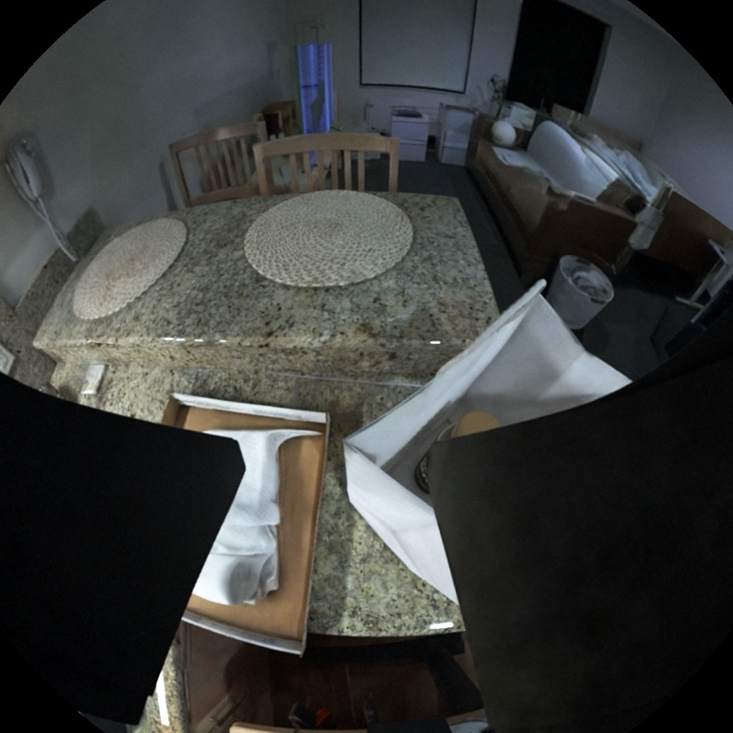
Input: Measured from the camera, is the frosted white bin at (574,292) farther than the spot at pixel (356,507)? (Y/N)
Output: Y.
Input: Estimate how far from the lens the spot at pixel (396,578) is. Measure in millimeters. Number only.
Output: 408
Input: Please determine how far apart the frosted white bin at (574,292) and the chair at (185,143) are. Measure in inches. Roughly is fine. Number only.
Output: 85
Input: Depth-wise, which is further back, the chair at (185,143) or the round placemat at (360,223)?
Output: chair
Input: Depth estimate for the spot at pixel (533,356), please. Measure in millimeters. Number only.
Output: 291
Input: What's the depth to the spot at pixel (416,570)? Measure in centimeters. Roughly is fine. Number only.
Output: 32
